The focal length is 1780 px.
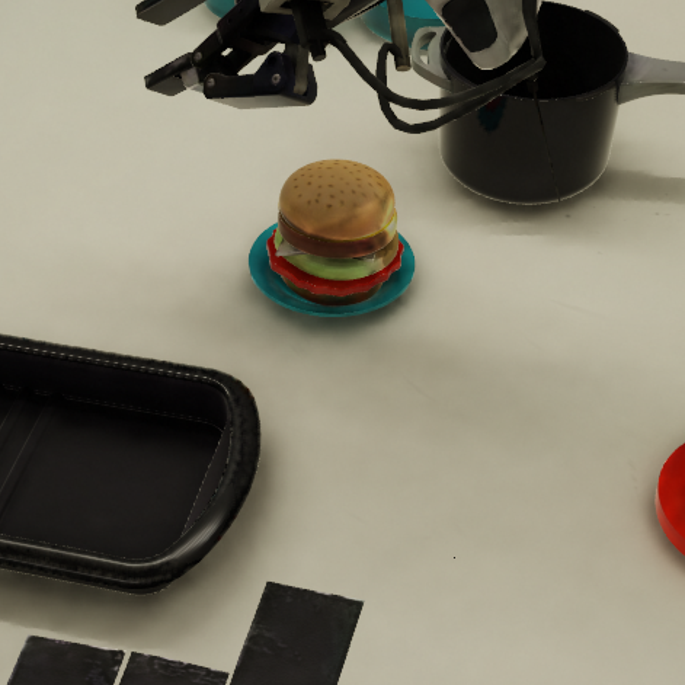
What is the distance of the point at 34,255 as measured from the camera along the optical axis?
42.35 inches

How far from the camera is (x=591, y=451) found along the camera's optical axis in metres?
0.956

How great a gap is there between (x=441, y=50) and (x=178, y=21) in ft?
0.835

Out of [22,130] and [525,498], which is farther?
[22,130]

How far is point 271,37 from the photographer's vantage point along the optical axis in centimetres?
92.8

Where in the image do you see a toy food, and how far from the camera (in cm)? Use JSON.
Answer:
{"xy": [320, 189], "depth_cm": 100.5}

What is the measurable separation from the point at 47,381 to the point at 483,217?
294 millimetres

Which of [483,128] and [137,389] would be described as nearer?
[137,389]

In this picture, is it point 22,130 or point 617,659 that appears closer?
point 617,659

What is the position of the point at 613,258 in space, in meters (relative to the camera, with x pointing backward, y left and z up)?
(-1.072, -0.163, 0.051)

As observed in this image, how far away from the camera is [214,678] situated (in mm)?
849

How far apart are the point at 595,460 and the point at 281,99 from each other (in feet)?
0.830

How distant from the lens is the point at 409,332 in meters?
1.025

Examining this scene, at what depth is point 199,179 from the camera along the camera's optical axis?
112.9 centimetres

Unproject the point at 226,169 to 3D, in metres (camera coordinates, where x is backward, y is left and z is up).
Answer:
(-1.136, 0.074, 0.110)

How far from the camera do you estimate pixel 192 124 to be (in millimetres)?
1172

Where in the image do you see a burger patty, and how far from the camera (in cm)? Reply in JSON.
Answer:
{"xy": [359, 246], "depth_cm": 100.7}

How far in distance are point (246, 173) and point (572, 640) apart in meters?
0.406

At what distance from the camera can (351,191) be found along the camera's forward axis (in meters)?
1.004
